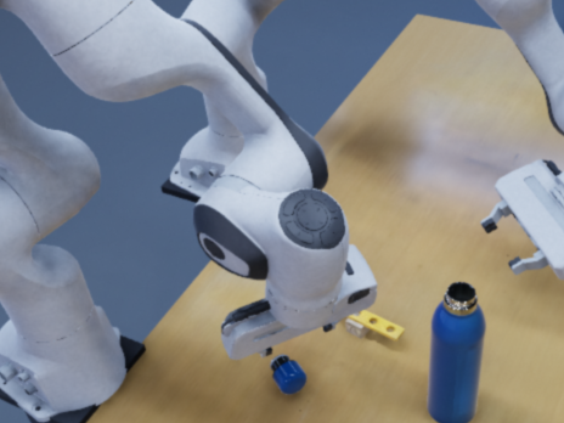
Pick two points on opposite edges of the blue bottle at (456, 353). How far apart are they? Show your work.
Physical size: about 6.6 cm
Opposite edges: (429, 352), (482, 355)
Apparent size = sqrt((482 - 429)^2 + (355 - 352)^2) = 53 px
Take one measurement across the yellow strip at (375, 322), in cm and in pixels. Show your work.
Physical size: about 7.4 cm
Opposite edges: (358, 315), (401, 335)
Apparent size = sqrt((401 - 358)^2 + (335 - 315)^2) = 47 px
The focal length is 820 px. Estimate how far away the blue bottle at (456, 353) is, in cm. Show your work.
Distance = focal length * physical size / apparent size = 820 * 6.6 / 53 = 102.1 cm
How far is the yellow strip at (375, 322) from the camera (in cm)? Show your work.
Distance = focal length * physical size / apparent size = 820 * 7.4 / 47 = 129.1 cm
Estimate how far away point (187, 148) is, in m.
1.504
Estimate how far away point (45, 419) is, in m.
1.177
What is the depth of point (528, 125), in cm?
159.6
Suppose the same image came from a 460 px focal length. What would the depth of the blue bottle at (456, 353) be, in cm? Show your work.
Distance = focal length * physical size / apparent size = 460 * 6.6 / 53 = 57.3 cm
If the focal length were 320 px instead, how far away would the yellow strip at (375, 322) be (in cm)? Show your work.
Distance = focal length * physical size / apparent size = 320 * 7.4 / 47 = 50.4 cm
